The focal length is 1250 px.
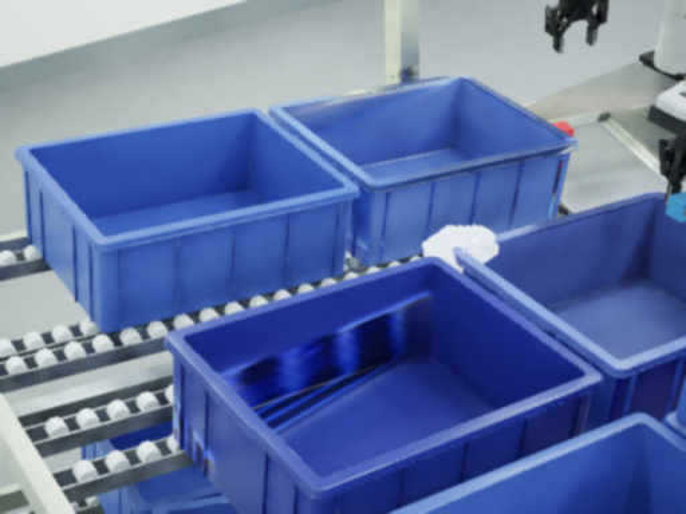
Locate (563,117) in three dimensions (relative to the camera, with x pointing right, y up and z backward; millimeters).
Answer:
(478, 304, -2721)

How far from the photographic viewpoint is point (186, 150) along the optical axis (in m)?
2.281

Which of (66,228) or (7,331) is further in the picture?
(7,331)

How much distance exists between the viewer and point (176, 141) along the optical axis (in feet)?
7.407

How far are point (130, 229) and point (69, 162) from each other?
163 millimetres

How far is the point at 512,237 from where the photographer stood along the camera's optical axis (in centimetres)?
197.3

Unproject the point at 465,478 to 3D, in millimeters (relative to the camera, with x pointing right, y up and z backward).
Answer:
(155, -280, -1585)

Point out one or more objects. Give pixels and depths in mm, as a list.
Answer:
- blue block (677,208): 2006 mm
- blue bin (106,233): 2210 mm

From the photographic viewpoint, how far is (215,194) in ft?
7.758

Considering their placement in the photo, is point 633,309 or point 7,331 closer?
point 633,309

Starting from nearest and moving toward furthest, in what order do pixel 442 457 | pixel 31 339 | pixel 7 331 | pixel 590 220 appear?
pixel 442 457
pixel 31 339
pixel 590 220
pixel 7 331

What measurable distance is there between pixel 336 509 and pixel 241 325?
35.3 centimetres

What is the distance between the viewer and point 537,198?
2342 millimetres

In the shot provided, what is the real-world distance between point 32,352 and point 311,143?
2.051ft

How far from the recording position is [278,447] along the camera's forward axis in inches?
58.00

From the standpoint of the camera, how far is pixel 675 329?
6.839ft

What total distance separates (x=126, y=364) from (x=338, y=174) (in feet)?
4.338

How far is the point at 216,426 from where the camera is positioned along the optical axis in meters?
1.607
